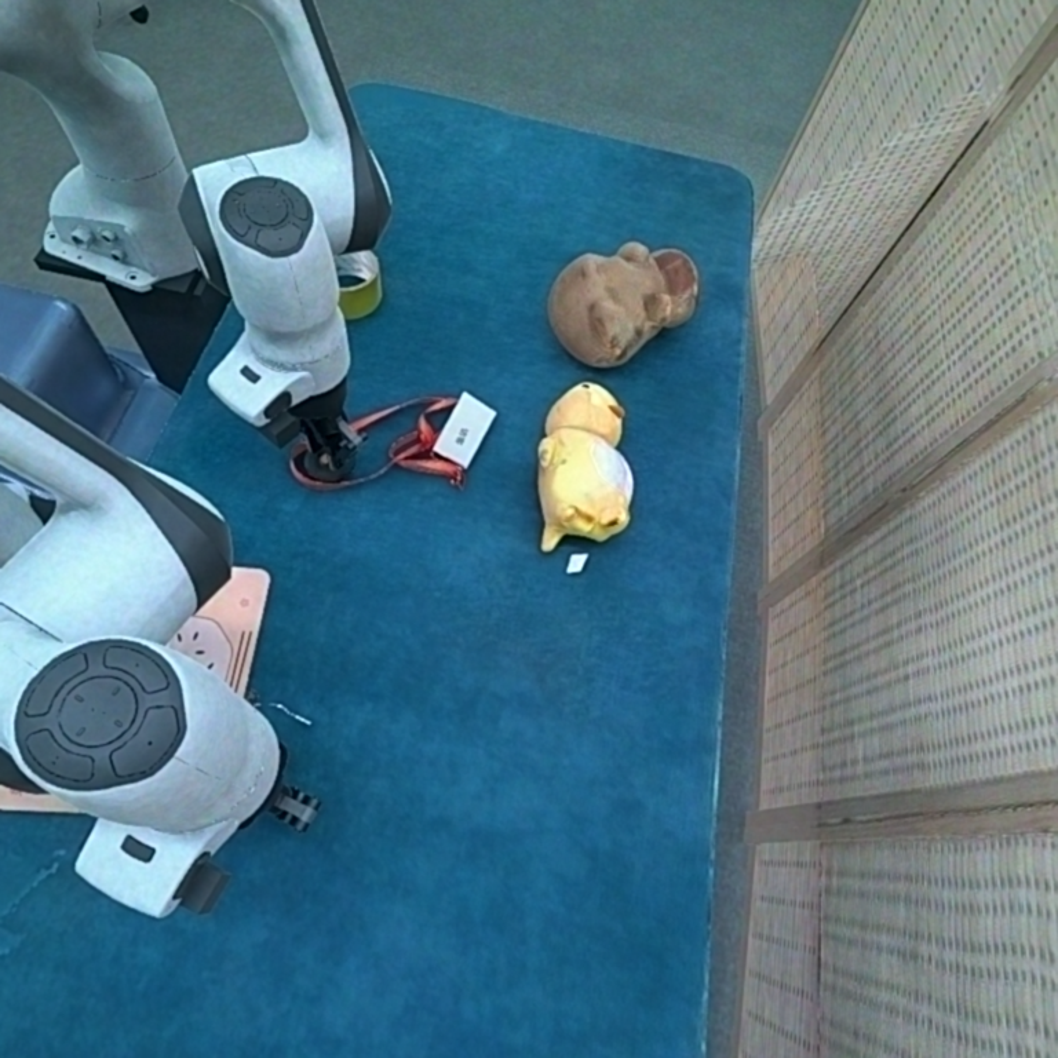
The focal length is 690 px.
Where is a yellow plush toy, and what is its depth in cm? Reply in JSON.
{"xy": [582, 433], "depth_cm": 81.6}
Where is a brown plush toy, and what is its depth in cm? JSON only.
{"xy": [635, 296], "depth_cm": 88.8}
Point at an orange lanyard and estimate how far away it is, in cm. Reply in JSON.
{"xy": [467, 431], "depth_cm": 88.6}
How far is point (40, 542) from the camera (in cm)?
38.7
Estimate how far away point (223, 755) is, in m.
0.367
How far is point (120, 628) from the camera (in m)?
0.385
